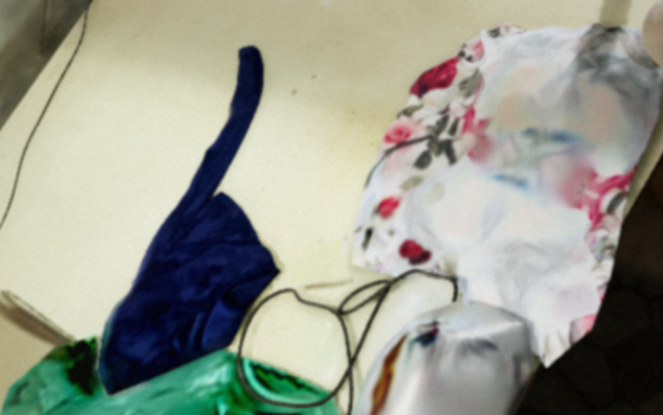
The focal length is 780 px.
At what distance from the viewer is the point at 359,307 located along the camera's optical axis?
5.208 ft

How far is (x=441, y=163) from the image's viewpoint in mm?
1607

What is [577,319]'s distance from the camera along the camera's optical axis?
1.388 m

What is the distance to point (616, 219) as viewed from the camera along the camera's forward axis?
1.414 meters

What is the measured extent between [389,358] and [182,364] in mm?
517

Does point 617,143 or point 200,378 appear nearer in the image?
point 617,143

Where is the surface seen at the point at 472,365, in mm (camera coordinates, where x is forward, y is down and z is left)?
(1369, 255, -224)

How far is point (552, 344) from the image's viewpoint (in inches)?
54.83

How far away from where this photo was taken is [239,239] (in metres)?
1.795

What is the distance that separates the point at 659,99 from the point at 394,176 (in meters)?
0.505

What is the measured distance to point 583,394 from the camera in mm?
2224

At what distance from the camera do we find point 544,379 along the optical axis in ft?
7.488

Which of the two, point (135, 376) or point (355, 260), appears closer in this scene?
point (355, 260)

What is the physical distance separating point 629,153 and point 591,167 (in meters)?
0.065

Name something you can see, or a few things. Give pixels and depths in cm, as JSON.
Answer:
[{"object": "white floral cloth", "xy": [498, 176], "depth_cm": 153.3}, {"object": "navy blue cloth", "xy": [197, 319], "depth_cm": 174.0}]

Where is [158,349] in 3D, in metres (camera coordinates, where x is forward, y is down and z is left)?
(1.762, 0.317, 0.393)

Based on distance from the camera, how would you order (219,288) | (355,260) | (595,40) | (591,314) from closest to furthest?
(591,314)
(595,40)
(355,260)
(219,288)

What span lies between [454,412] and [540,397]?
98.3cm
